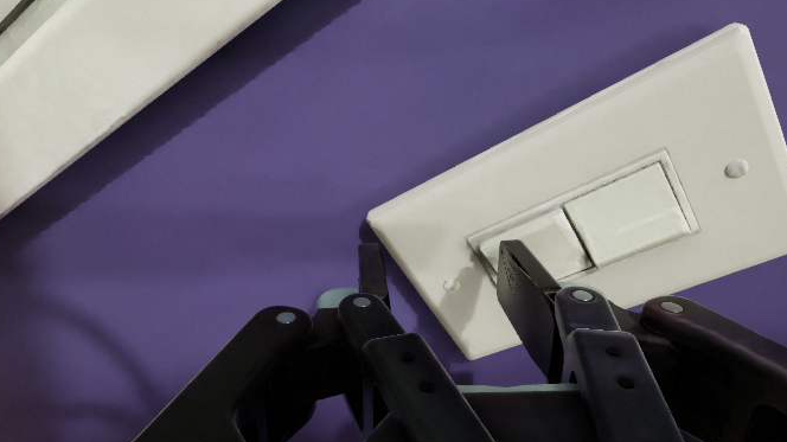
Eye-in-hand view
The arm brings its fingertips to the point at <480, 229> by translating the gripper 1.7 centimeters to the right, 0.9 centimeters up and 1.2 centimeters forward.
